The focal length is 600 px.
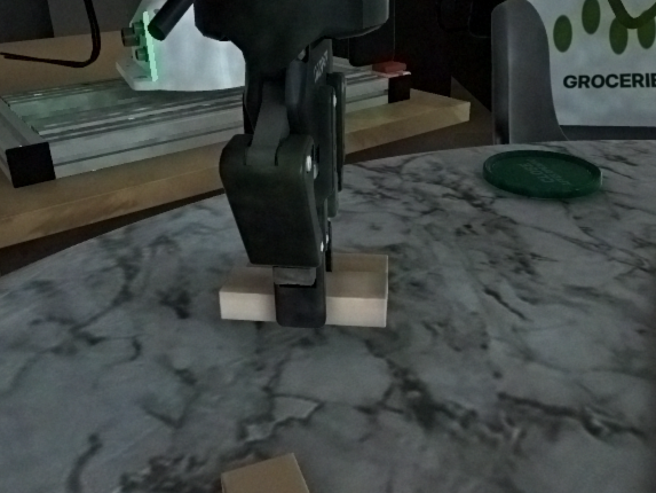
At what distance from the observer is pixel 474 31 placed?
5.432ft

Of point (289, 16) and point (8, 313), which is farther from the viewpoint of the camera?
point (8, 313)

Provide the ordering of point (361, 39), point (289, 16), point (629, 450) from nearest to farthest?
1. point (289, 16)
2. point (629, 450)
3. point (361, 39)

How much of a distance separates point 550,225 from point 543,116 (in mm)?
1007

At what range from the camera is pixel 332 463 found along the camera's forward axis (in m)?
0.228

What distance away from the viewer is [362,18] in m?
0.202

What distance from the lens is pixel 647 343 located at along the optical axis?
0.939ft

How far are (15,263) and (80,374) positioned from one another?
299mm

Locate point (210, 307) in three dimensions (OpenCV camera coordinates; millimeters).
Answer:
(-62, 31, 319)

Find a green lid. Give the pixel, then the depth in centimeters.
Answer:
(553, 182), 44.8 centimeters

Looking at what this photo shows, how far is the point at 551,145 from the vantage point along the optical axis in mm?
541

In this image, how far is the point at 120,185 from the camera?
0.557 m

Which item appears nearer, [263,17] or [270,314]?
[263,17]

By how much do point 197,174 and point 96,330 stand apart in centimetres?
30.8

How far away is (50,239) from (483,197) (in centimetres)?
37.2

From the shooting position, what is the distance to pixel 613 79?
1.447m

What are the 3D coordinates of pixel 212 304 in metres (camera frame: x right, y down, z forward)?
(-0.061, 0.030, 0.322)

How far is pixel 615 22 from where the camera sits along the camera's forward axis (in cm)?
138.6
